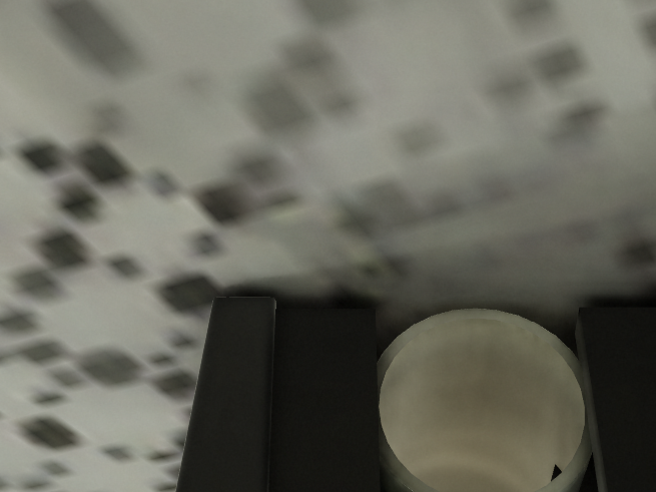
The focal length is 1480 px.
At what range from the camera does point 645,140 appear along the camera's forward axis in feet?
0.319

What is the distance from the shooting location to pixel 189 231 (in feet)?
0.347

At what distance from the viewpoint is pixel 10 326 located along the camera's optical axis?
0.382ft

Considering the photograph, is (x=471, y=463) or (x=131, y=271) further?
(x=471, y=463)

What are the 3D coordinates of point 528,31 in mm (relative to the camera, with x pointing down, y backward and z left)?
(-13, -88, -12)

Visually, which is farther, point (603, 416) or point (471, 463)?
point (471, 463)

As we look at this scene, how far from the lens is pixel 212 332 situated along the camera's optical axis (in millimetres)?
108

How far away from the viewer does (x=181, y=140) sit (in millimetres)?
97

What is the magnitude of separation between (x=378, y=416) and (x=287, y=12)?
0.031m

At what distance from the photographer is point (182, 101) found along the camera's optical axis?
0.308 ft

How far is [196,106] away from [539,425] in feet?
0.148

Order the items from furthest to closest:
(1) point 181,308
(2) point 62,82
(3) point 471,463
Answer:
(3) point 471,463
(1) point 181,308
(2) point 62,82

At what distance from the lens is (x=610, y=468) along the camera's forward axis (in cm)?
10.1

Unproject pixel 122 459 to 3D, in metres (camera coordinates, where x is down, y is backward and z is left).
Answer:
(0.020, -0.136, 0.019)

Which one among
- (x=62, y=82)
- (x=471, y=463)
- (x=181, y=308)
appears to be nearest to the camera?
(x=62, y=82)

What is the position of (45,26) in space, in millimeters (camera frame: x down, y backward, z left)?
(-13, -88, 17)

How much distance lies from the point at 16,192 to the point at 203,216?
0.043ft

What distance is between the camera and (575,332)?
11.3 cm

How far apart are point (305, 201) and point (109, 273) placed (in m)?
0.017

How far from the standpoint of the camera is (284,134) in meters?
0.097

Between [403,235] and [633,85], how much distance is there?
0.071ft

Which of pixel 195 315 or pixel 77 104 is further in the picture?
pixel 195 315
